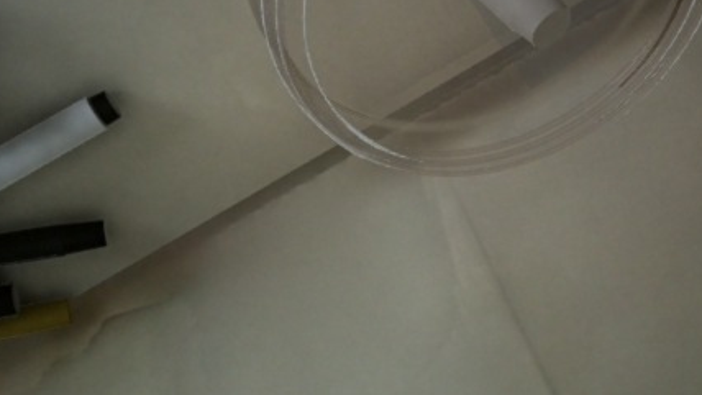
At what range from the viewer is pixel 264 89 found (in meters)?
0.381

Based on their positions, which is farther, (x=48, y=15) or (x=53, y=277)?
(x=53, y=277)

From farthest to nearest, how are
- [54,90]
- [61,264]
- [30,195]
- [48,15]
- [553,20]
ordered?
[61,264], [30,195], [54,90], [48,15], [553,20]

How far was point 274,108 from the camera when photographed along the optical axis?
1.277 feet

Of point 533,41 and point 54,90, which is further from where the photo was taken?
point 54,90

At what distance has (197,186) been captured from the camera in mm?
409

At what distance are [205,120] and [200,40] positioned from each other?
0.134ft

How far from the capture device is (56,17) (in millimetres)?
337

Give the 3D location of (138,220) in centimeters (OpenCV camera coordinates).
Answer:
(-9.7, 1.0, 41.5)

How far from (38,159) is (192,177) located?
0.232ft

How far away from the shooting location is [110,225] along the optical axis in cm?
41.3

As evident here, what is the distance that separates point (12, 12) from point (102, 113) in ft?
0.163

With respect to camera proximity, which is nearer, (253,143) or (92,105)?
(92,105)

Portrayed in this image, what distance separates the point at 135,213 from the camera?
41.1cm

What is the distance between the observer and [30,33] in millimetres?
339

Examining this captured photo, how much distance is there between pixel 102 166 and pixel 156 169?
0.074ft

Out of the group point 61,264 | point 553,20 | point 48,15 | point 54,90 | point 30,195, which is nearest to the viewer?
point 553,20

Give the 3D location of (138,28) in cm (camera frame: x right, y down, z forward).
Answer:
(-8.3, -6.6, 34.8)

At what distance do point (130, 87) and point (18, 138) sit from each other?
47 millimetres

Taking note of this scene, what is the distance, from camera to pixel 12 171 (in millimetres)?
355

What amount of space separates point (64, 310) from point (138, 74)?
5.15 inches

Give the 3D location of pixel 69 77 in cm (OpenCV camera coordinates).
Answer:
(-11.1, -4.8, 35.6)

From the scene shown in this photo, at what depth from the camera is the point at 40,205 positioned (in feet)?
1.297
